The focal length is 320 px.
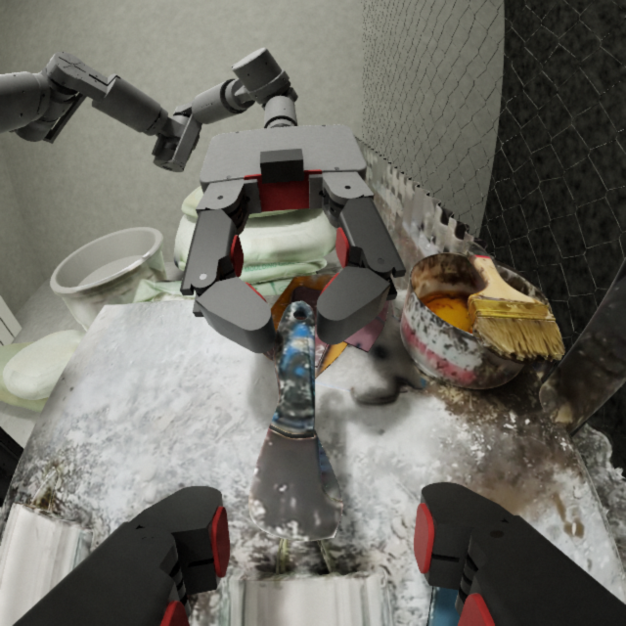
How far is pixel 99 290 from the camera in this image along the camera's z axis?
0.927m

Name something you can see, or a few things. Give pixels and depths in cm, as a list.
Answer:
- wide paint brush (499, 315): 27.1 cm
- round grey container (125, 276): 97.3 cm
- putty knife (292, 511): 14.6 cm

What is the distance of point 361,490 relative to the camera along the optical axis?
0.790 feet

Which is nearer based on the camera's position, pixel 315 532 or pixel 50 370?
pixel 315 532

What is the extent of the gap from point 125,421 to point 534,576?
367mm

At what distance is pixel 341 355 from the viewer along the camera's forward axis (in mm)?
370

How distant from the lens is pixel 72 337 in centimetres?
121.5

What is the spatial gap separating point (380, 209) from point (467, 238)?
28.60 inches

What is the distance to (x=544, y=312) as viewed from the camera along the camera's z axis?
27.2 cm

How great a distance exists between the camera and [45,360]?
1.007 m

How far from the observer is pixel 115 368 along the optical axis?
0.355m

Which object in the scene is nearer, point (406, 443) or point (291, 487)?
point (291, 487)

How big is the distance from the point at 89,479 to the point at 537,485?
442 mm

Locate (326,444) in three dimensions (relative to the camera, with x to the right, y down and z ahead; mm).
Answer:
(12, 123, 279)

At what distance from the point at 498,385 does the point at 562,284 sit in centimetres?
163.1

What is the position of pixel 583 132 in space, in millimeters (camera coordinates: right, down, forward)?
(1379, -920, 999)

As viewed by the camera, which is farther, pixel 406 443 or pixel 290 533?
pixel 406 443

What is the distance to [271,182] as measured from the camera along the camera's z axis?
284 mm
